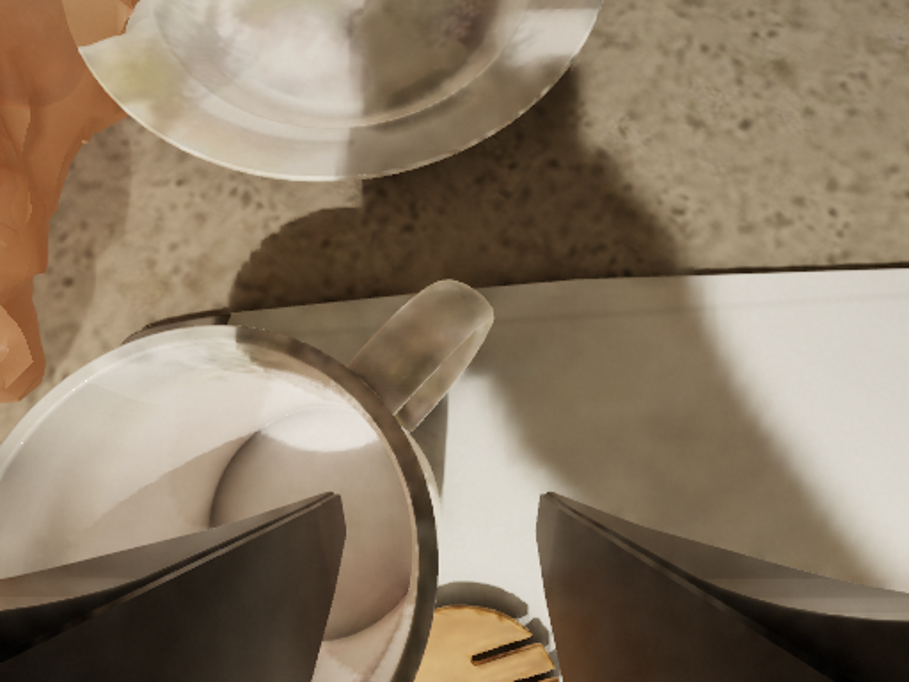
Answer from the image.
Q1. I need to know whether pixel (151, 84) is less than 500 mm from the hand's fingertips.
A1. yes

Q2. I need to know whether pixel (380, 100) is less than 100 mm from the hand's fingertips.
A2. no

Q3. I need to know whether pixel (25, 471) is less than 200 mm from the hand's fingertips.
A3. yes

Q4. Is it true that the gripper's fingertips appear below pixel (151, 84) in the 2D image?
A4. yes

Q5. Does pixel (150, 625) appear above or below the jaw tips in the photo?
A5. below

